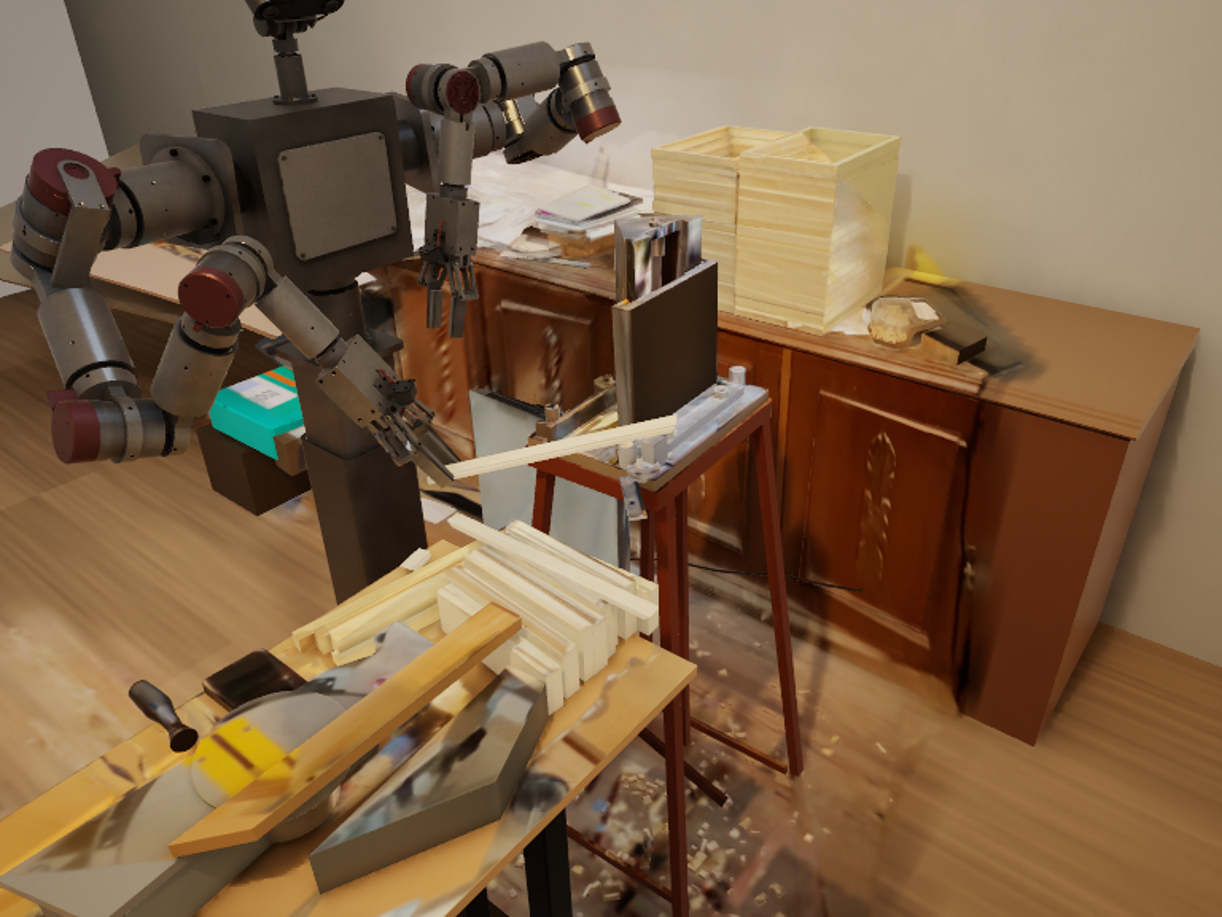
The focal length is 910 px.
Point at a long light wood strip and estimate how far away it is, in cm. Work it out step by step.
Location: (511, 457)
Edge pixels: (450, 472), (676, 422)
Size in pixels = √((676 − 450)² + (472 − 422)²) = 231 px
Real size ≈ 30.9 cm
Distance from the camera = focal length × real size ÷ size in pixels = 910 × 30.9 ÷ 231 = 121.7 cm
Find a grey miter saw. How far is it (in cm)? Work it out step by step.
Location: (284, 736)
Edge pixels: (232, 711), (314, 827)
Size in pixels = √((314 − 232)² + (827 − 711)²) = 142 px
Real size ≈ 15.7 cm
Distance from the camera = focal length × real size ÷ size in pixels = 910 × 15.7 ÷ 142 = 100.6 cm
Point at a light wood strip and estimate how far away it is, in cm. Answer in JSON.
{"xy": [549, 564], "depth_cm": 119.7}
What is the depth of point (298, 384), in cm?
169.8
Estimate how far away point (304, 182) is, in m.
1.435
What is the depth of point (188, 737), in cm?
103.6
